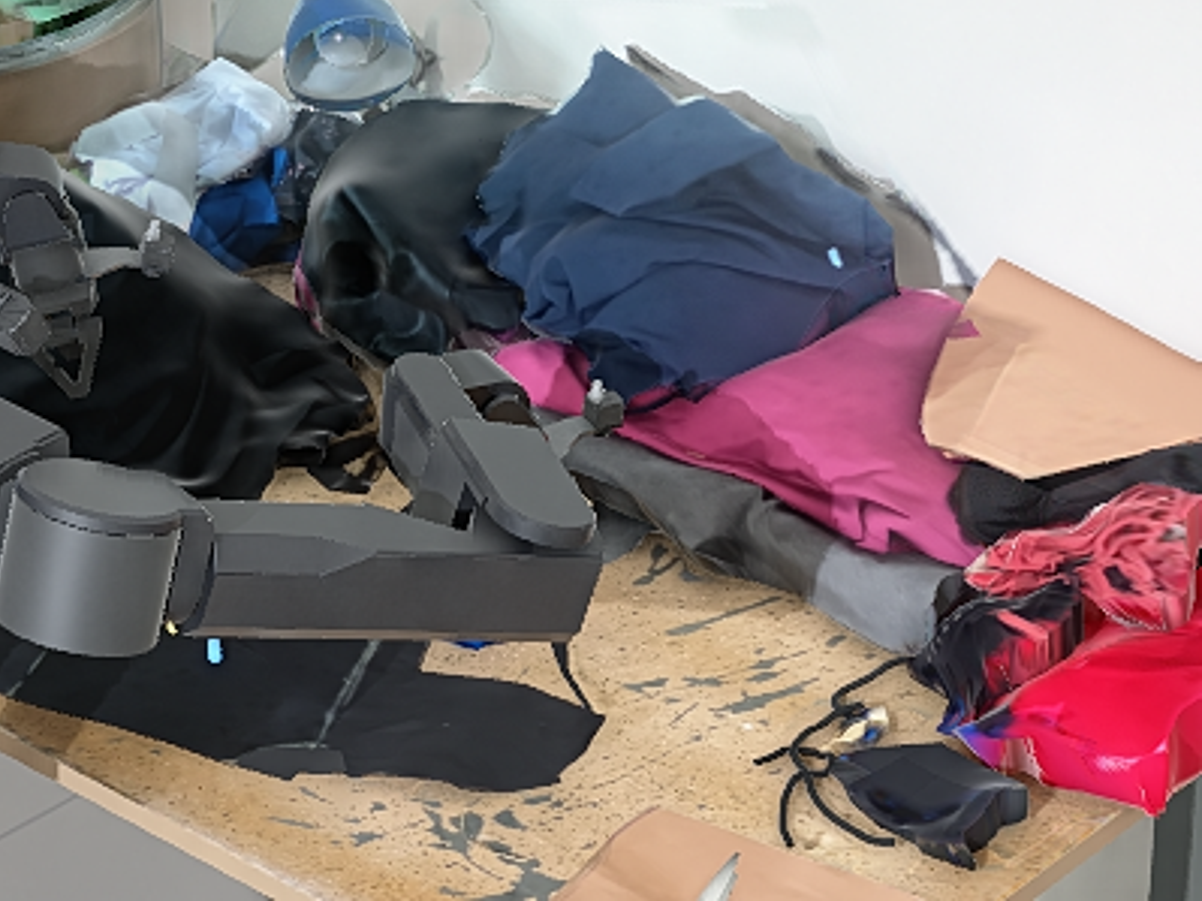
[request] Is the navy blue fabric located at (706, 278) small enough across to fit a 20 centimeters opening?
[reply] nope
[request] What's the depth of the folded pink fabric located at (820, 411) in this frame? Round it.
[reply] 433 centimeters
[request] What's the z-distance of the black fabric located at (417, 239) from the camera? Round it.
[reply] 452 centimeters
